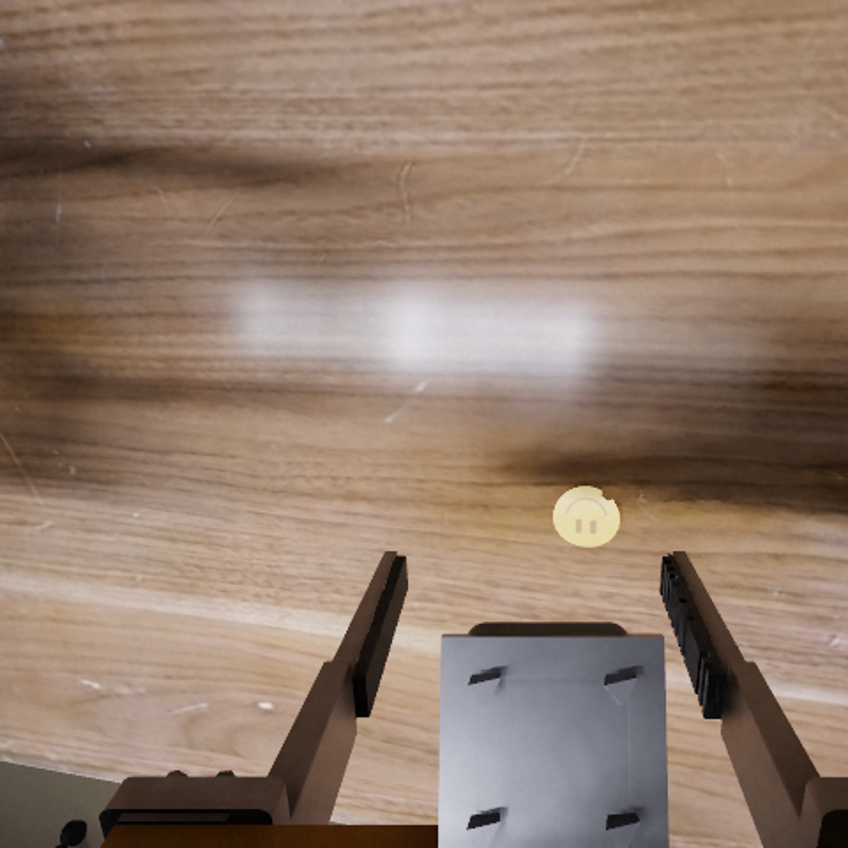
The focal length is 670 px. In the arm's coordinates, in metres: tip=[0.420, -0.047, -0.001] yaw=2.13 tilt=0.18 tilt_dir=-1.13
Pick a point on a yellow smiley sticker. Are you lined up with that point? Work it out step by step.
Yellow smiley sticker: at (580, 527)
Where the gripper would land: (559, 494)
Error right in the image ~ 0.008 m
Error up in the image ~ -0.011 m
Image right, in the arm's axes = (cos(yaw), sin(yaw)) = (cos(2.13), sin(2.13)) = (-0.531, 0.848)
Image up, in the arm's axes = (-sin(yaw), cos(yaw)) = (-0.848, -0.531)
Move = error right * image right + error up * image up = 0.008 * (-0.531, 0.848) + (-0.011) * (-0.848, -0.531) = (0.005, 0.013) m
Goal = tip + move = (0.420, -0.047) + (0.005, 0.013) = (0.425, -0.034) m
Length of the move = sqrt(0.005**2 + 0.013**2) = 0.014 m
Lined up (within 0.02 m)? 0.014 < 0.02, so yes
